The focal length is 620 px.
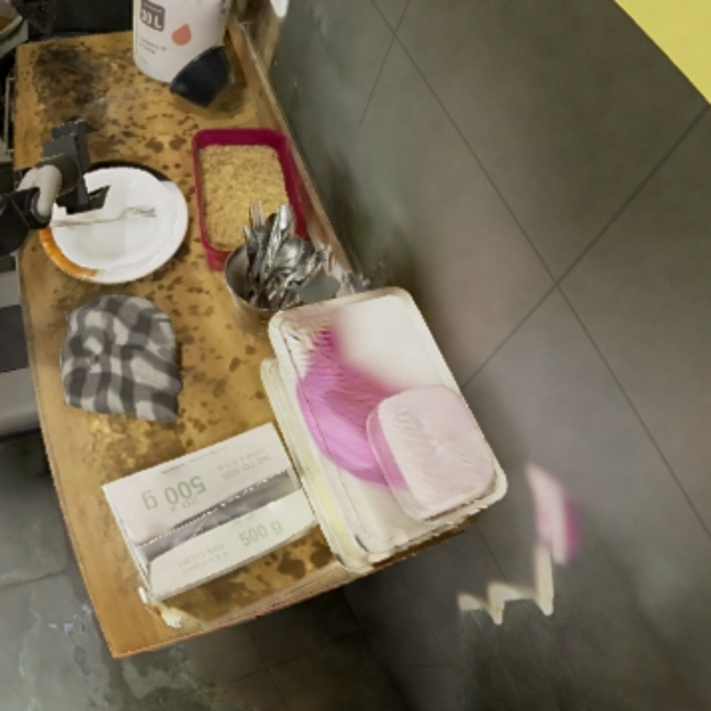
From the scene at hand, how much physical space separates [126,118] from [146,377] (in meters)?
0.58

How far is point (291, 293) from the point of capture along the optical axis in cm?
98.0

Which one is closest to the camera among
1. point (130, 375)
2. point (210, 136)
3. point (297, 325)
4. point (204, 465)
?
point (297, 325)

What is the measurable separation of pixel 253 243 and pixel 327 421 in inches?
12.99

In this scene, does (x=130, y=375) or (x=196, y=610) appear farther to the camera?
(x=130, y=375)

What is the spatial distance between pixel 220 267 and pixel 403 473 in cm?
51.9

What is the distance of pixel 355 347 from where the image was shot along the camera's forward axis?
764 millimetres

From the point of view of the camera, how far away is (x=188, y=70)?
3.543 feet

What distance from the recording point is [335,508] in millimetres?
790

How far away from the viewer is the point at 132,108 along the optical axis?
1.14 metres

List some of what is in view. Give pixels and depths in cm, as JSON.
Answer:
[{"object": "pink block", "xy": [403, 441], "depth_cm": 68.3}, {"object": "magenta tub", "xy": [226, 140], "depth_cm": 109.9}, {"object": "container", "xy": [325, 361], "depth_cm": 74.5}, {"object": "grey checked cloth", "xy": [132, 351], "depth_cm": 86.8}, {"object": "white cardboard box", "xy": [234, 506], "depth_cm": 80.3}]

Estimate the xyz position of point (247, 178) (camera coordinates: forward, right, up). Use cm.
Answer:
(105.4, -19.6, 30.5)

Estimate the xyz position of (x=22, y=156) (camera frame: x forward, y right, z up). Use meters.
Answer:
(1.024, -0.646, 0.341)

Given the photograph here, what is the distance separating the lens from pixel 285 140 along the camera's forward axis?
1.11 metres

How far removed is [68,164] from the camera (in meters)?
0.80

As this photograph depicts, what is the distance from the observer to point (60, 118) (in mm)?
1085

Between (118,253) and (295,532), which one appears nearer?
(295,532)

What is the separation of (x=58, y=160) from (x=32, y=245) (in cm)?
23.1
